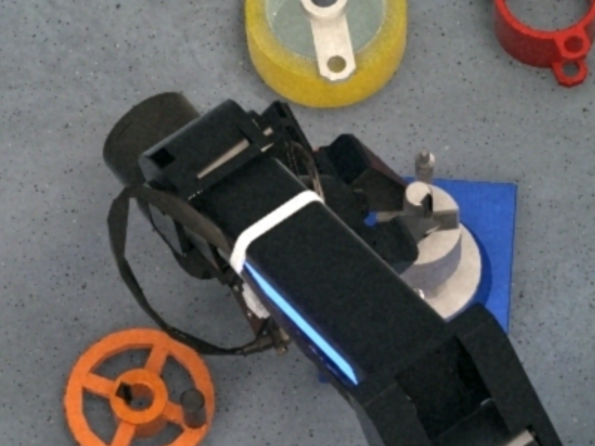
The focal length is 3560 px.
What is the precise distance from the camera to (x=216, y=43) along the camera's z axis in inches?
94.69

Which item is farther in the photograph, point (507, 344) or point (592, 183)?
point (592, 183)

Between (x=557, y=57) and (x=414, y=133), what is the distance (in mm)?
108

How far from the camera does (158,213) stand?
2.018 metres

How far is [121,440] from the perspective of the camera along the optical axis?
2.273 meters

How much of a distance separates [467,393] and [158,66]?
601 mm

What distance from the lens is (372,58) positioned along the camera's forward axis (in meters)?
2.347

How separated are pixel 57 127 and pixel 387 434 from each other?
2.050 ft

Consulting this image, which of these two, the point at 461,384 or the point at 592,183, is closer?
the point at 461,384

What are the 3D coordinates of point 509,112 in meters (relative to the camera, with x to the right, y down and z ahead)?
(0.142, -0.074, 2.381)

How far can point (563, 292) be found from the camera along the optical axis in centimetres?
233.2

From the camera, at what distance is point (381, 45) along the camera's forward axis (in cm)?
235.0

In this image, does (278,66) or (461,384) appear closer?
(461,384)

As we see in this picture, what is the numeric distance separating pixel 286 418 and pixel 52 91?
0.925 ft

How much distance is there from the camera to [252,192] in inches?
76.94

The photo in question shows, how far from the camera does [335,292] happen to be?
1.884 m

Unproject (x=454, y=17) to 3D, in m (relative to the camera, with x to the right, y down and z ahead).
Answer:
(0.106, -0.139, 2.408)
